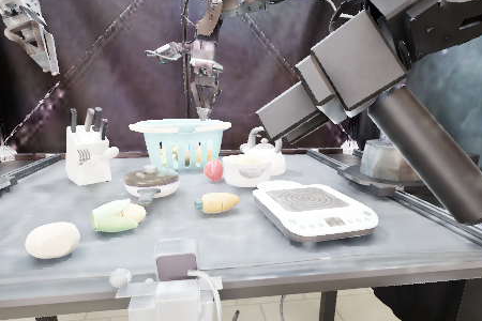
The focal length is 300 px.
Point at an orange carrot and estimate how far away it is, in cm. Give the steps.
Position in the image: (212, 199)
Endpoints: (194, 202), (238, 202)
Apparent size = 238 − 194 = 44 px
True size ≈ 8.2 cm
Depth = focal length × true size / apparent size = 300 × 8.2 / 44 = 55.9 cm
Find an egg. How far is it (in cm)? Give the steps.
Position in the image: (43, 237)
Endpoints: (50, 223), (54, 257)
Apparent size = √((54 − 50)² + (257 − 223)²) = 34 px
True size ≈ 4.2 cm
Depth = focal length × true size / apparent size = 300 × 4.2 / 34 = 37.1 cm
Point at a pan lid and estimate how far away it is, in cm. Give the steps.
Position in the image: (147, 176)
Endpoints: (124, 175), (179, 175)
Apparent size = 179 − 124 = 55 px
True size ≈ 11.2 cm
Depth = focal length × true size / apparent size = 300 × 11.2 / 55 = 61.1 cm
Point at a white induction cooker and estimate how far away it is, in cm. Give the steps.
Position in the image: (311, 217)
Endpoints: (268, 217), (369, 208)
Apparent size = √((369 − 268)² + (217 − 208)²) = 101 px
True size ≈ 15.9 cm
Depth = focal length × true size / apparent size = 300 × 15.9 / 101 = 47.2 cm
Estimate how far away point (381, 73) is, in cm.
18.0
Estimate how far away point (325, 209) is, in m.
0.462
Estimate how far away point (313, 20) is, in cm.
99.3
